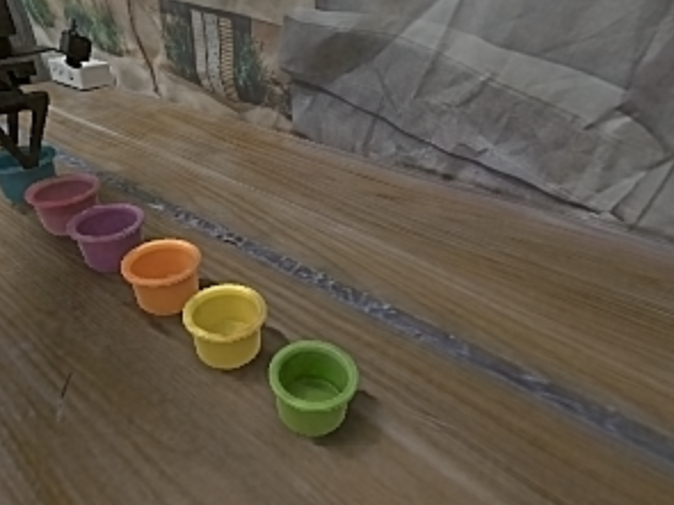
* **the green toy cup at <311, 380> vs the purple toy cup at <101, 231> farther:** purple toy cup
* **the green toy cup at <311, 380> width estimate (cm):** 4.5
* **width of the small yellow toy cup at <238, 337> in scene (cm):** 4.6
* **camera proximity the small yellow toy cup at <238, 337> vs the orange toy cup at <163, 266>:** small yellow toy cup
